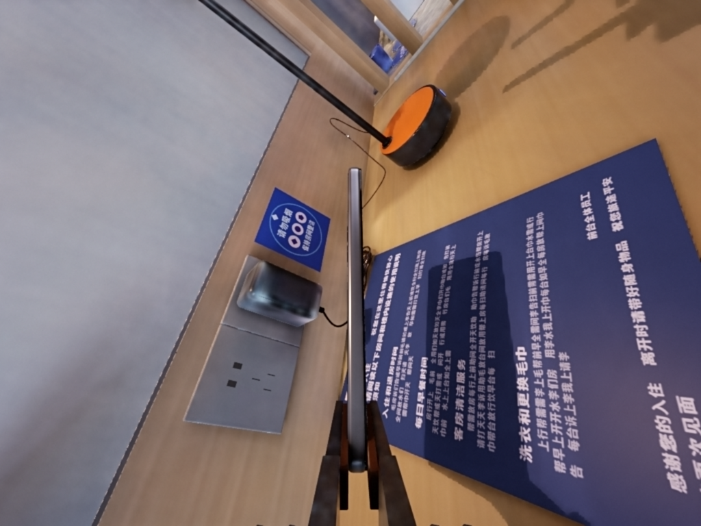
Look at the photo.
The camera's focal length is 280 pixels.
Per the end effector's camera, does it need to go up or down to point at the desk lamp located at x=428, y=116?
up
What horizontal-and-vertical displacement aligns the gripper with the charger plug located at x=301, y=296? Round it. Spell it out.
left five centimetres; up four centimetres
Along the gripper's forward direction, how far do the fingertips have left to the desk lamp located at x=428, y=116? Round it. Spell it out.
twenty centimetres
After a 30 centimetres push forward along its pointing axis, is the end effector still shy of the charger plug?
no
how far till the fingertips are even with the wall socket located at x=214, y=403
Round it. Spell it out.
ten centimetres
